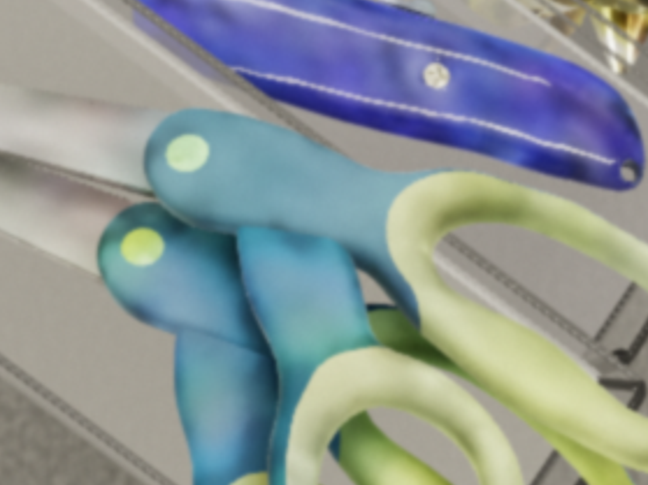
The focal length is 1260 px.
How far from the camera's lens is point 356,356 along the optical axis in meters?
0.215

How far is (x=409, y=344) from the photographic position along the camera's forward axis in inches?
9.18

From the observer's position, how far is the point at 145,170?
23.6 centimetres

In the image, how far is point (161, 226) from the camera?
0.793ft

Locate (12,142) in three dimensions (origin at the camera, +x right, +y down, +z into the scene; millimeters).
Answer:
(-58, -19, 243)

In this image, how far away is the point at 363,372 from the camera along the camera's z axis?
0.703 feet

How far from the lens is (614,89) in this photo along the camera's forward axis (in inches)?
12.01

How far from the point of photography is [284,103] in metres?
0.301

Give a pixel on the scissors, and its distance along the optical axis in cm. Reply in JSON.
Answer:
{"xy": [270, 172], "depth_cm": 23.2}

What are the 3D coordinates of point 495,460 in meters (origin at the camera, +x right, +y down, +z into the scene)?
(0.028, 0.036, 0.206)

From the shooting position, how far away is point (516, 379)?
211 millimetres

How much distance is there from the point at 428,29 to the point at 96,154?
0.098m
